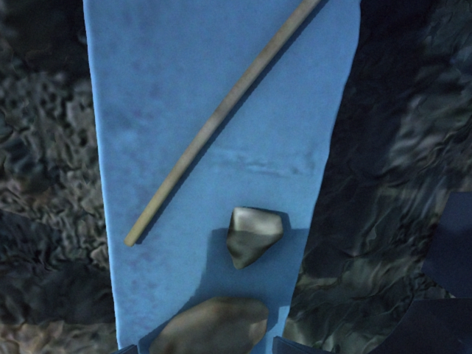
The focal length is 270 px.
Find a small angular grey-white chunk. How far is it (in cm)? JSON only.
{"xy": [245, 249], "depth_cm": 12.4}
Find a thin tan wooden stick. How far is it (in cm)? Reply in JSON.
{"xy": [202, 139], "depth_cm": 10.3}
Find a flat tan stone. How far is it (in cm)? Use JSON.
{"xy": [217, 334], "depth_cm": 13.8}
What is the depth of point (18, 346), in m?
0.37
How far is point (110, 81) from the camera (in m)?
0.09
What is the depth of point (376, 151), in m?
0.33
